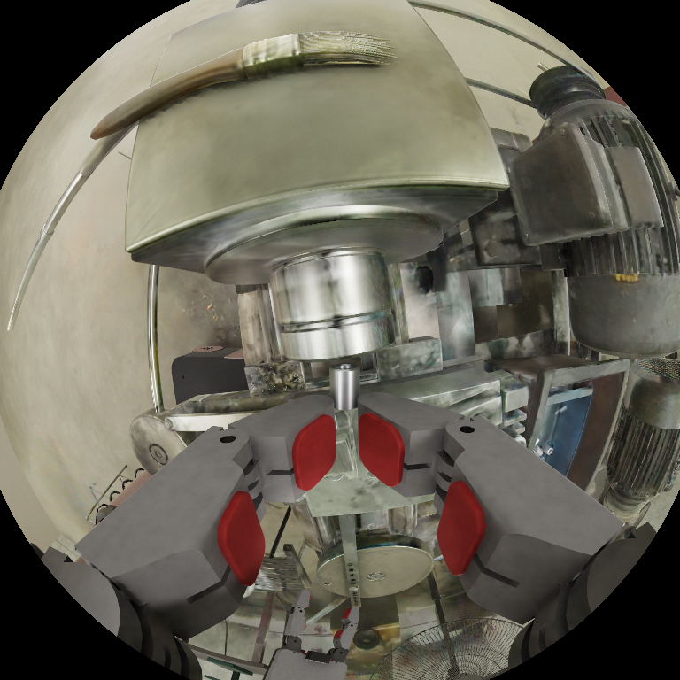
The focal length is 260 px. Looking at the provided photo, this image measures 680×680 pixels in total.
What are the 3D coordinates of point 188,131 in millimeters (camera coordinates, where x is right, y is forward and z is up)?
(-61, 66, 84)

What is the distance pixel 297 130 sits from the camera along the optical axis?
6.7 centimetres

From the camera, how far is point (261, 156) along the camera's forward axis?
6.9 centimetres

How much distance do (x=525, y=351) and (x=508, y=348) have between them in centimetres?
4.4

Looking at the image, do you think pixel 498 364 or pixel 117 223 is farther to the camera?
pixel 117 223

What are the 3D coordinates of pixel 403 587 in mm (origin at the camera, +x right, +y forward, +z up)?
(116, 302, -454)

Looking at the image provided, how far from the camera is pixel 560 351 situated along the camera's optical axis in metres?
0.384

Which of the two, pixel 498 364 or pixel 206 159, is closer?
pixel 206 159

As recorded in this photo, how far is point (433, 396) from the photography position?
181 mm

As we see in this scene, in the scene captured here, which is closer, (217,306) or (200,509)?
(200,509)

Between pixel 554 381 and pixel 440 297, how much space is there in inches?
8.26

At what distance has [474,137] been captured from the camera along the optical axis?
6.7 centimetres

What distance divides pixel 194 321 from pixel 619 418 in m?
1.570

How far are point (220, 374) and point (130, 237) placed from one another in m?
0.862

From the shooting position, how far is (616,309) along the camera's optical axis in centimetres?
15.3

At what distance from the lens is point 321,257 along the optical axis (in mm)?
119

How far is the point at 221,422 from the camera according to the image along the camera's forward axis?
20.7 cm
